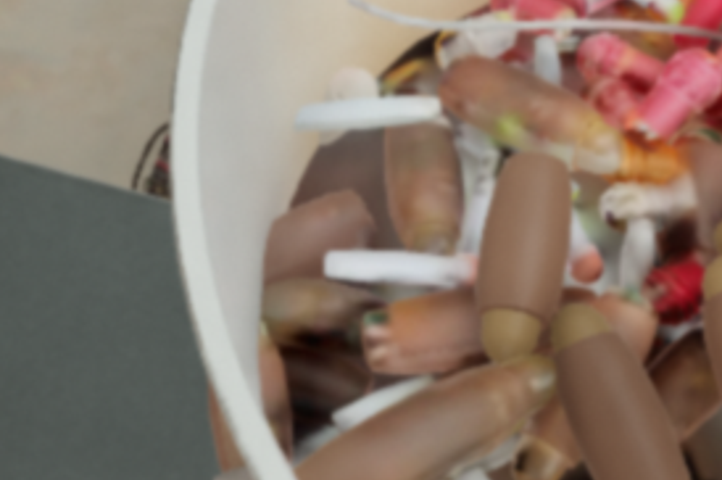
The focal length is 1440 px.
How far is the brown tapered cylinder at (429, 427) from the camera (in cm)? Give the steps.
Real span ≈ 1.3 cm
Endpoints: (411, 395), (454, 471)
Span in the image = √((454 - 411)² + (471 - 395)²) = 87 px
Depth = focal length · real span / span in the image = 1440 · 1.3 / 87 = 21.5 cm
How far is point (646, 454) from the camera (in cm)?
20.7
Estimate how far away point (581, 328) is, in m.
0.218
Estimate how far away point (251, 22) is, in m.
0.207
